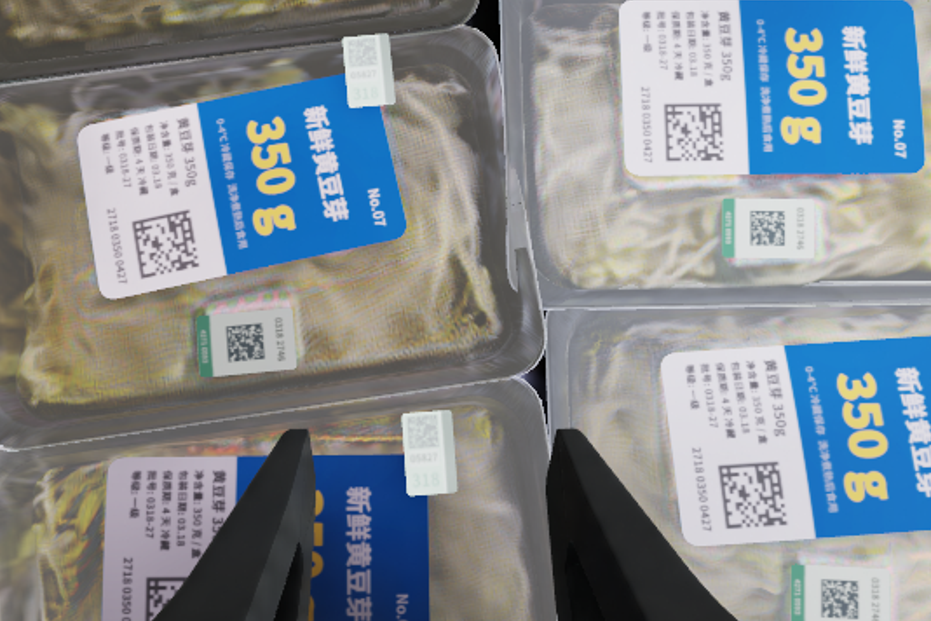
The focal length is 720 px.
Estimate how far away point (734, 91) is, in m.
0.24
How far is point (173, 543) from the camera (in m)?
0.22
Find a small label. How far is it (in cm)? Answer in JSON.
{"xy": [424, 466], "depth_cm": 22.2}
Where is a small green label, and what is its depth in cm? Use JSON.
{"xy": [360, 58], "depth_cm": 24.0}
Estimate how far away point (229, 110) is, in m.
0.24
